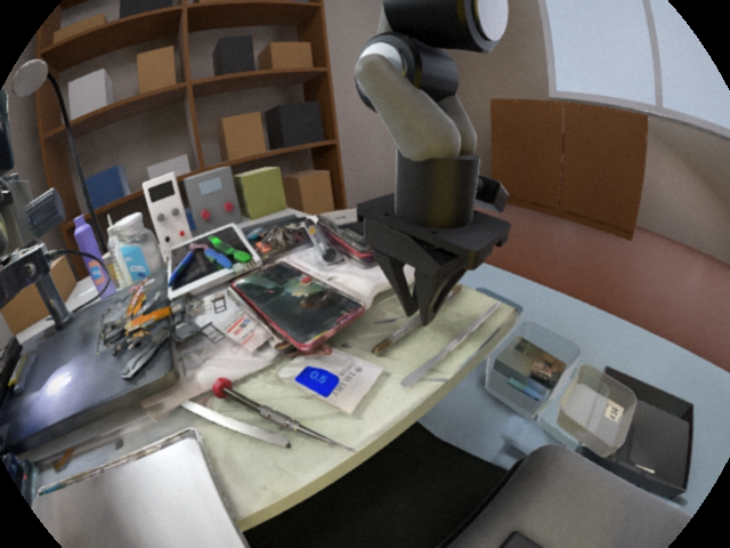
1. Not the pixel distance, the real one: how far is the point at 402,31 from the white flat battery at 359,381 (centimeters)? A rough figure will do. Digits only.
25
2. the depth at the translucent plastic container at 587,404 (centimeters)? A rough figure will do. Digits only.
38
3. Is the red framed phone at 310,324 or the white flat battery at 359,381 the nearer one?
white flat battery
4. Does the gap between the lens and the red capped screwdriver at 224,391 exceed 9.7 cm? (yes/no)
yes
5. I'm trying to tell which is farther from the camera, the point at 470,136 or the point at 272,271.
point at 272,271
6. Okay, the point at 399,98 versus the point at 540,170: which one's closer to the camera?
point at 399,98
